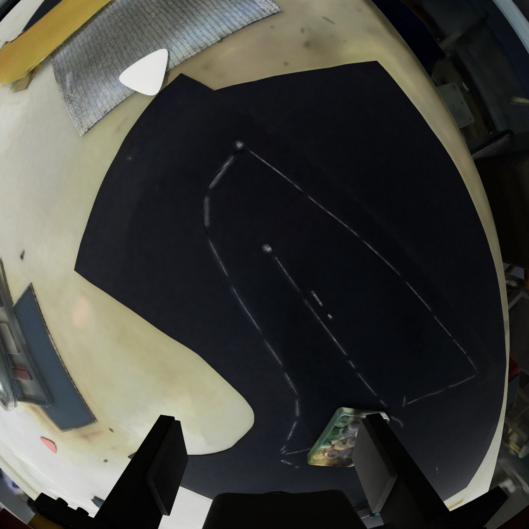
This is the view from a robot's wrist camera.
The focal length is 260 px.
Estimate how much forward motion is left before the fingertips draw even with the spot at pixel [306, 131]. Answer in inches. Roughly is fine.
Roughly 4 in.
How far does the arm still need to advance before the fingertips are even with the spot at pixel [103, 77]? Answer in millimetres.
About 85 mm.
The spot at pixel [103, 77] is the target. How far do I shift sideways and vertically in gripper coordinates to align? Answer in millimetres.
Go 148 mm to the left and 243 mm up.
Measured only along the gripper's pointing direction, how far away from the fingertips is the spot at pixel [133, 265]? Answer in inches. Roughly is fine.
About 4 in.
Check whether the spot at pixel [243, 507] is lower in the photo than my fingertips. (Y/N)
Y.
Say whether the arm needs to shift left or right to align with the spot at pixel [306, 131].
Right, judging by the image.
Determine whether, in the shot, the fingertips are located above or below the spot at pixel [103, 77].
The fingertips appear below the spot at pixel [103, 77] in the shot.
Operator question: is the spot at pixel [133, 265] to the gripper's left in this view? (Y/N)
Y
